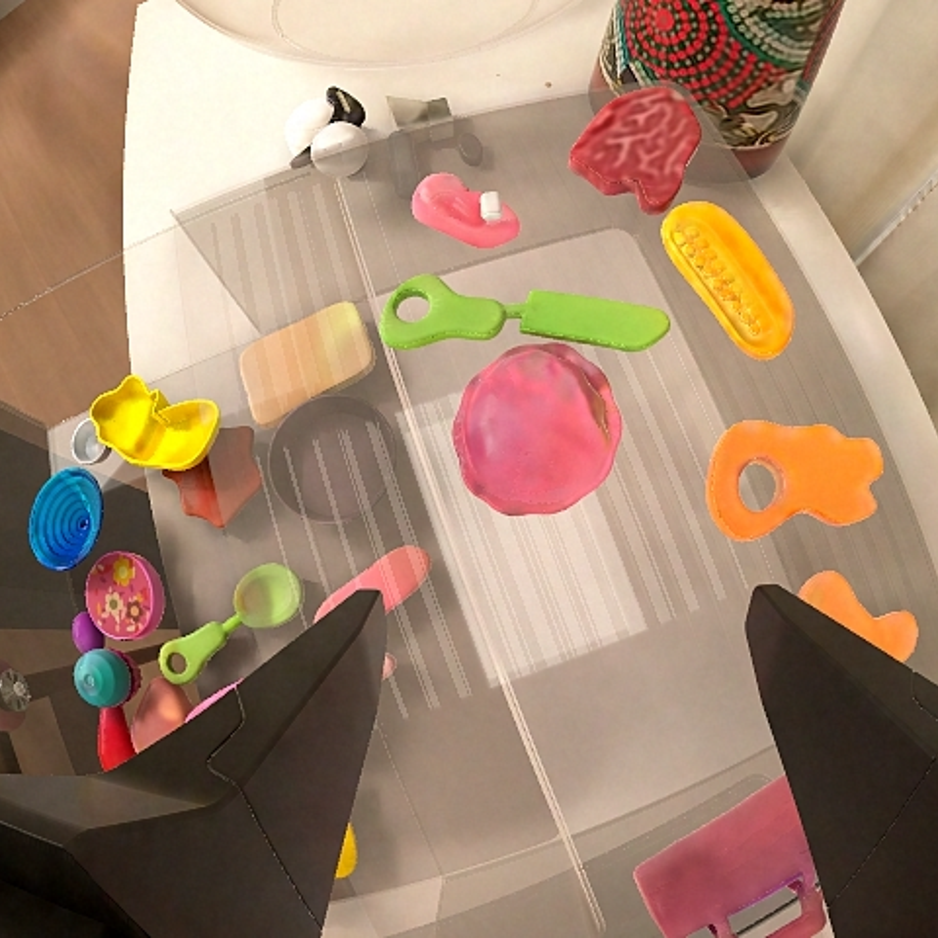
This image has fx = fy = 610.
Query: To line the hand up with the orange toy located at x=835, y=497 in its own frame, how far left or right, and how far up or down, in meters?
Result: 0.10 meters right and 0.02 meters down
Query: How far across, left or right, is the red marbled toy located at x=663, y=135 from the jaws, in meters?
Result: 0.05 meters right
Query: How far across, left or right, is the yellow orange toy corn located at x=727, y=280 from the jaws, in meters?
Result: 0.07 meters right
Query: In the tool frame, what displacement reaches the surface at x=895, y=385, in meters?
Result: 0.24 meters right, 0.03 meters down and 0.26 meters forward
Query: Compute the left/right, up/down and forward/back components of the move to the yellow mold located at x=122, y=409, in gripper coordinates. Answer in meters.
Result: 0.24 meters left, 0.03 meters down and 0.20 meters forward
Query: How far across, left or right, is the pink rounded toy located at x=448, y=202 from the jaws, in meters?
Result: 0.03 meters left
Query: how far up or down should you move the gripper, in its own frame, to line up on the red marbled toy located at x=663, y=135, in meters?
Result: 0.10 meters up
